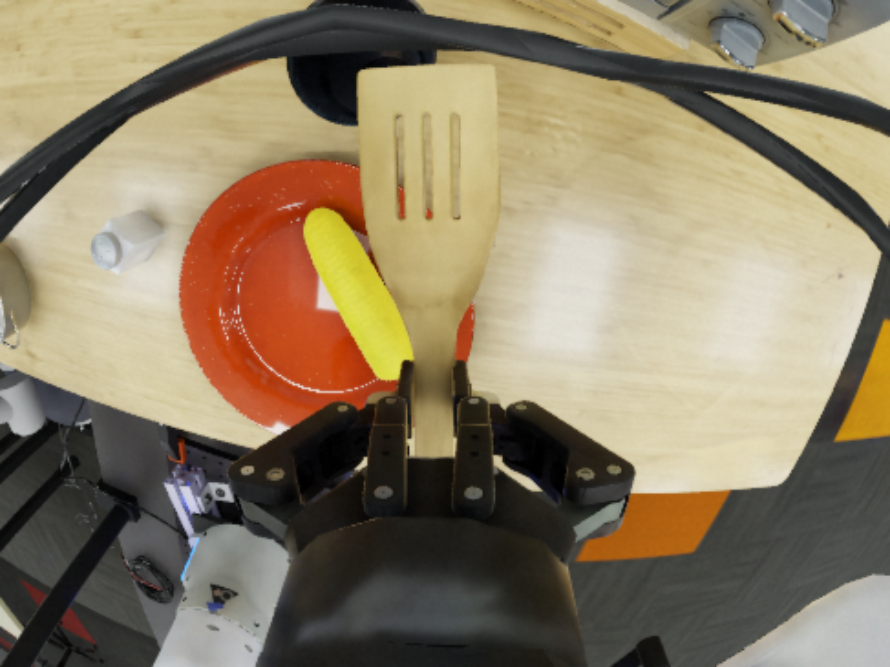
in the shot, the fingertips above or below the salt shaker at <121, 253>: below
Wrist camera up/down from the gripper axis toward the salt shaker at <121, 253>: up
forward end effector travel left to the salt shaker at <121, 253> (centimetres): 10.2
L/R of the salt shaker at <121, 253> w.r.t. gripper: left
